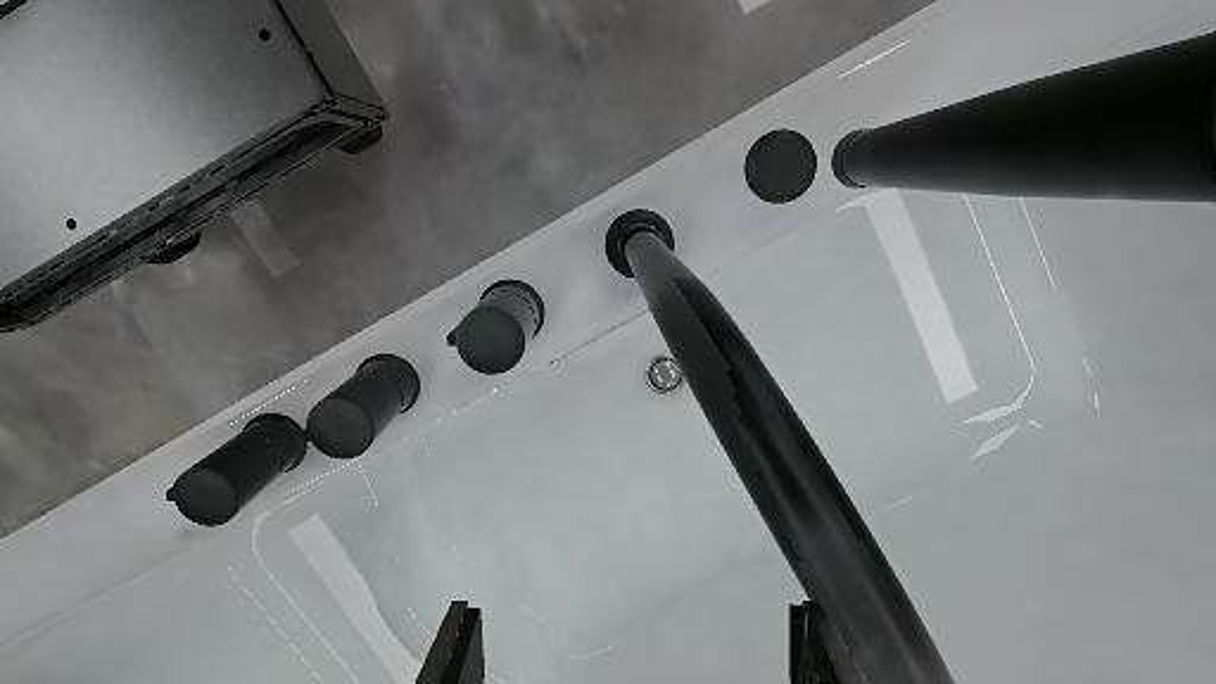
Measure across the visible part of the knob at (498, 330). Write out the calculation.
True size ≈ 3.7 cm
Edges: (477, 306), (522, 356)
Size in the image = sqrt((522 - 477)^2 + (356 - 306)^2) = 67 px
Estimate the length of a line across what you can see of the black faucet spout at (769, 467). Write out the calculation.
True size ≈ 2.2 cm
Edges: (743, 483), (814, 440)
Size in the image = sqrt((814 - 743)^2 + (483 - 440)^2) = 83 px
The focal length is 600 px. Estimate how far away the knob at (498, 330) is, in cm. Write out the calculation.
Depth = focal length * true size / size in the image = 600 * 3.7 / 67 = 33.1 cm
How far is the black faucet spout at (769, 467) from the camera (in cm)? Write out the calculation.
Depth = focal length * true size / size in the image = 600 * 2.2 / 83 = 15.9 cm
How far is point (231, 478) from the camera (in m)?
0.36
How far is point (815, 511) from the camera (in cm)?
15.1
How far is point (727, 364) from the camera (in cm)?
17.2
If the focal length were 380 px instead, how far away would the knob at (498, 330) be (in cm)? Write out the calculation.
Depth = focal length * true size / size in the image = 380 * 3.7 / 67 = 21.0 cm
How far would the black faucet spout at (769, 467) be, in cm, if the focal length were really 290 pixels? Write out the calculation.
Depth = focal length * true size / size in the image = 290 * 2.2 / 83 = 7.7 cm
